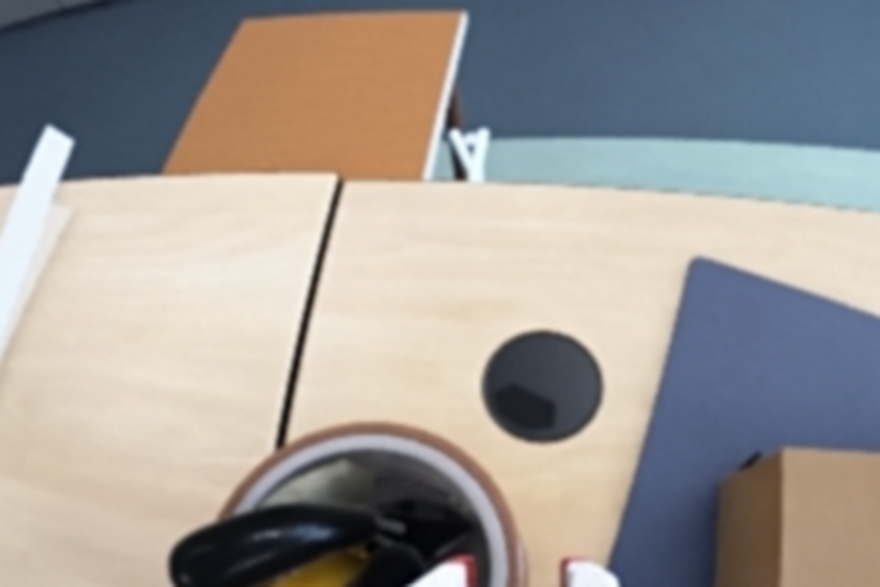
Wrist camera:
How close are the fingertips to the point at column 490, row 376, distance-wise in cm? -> roughly 11.4cm
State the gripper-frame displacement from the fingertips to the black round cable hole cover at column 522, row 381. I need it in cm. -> 0.3cm to the right; 4.5cm up; 10.1cm forward
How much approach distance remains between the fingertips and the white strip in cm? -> roughly 13.7cm
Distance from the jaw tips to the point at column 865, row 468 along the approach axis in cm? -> roughly 1.9cm
